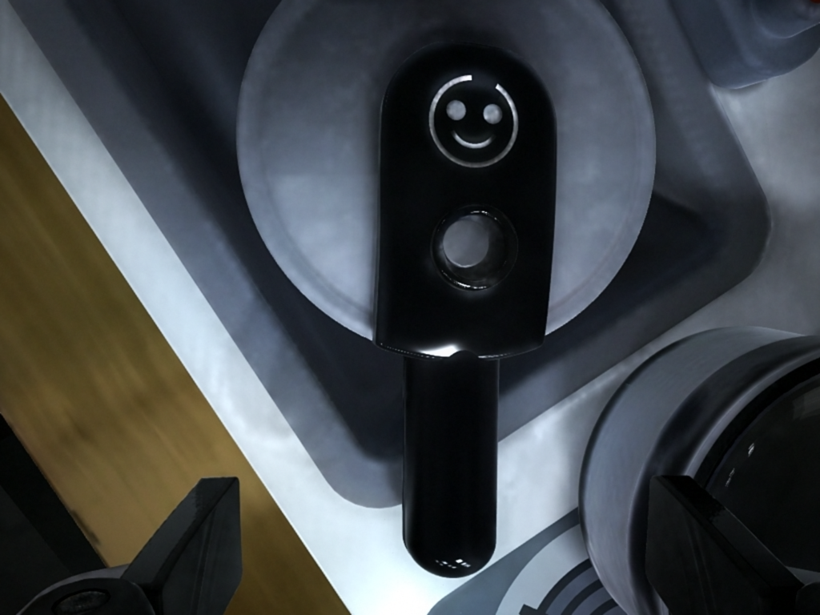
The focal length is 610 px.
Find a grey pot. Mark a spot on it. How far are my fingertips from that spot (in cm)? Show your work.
Where the fingertips would meet: pixel (443, 499), depth ≈ 12.5 cm
Grey pot: pixel (700, 365), depth ≈ 19.3 cm
Forward = object depth - fingertip depth = 19.3 - 12.5 = 6.8 cm
Right of the fingertips ≈ 8.5 cm
Down from the fingertips ≈ -2.1 cm
Distance = √(forward² + right² + down²) = √(6.8² + 8.5² + (-2.1)²) = 11.1 cm
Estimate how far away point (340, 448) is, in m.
0.204
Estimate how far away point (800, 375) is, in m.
0.162
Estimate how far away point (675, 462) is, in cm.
16.9
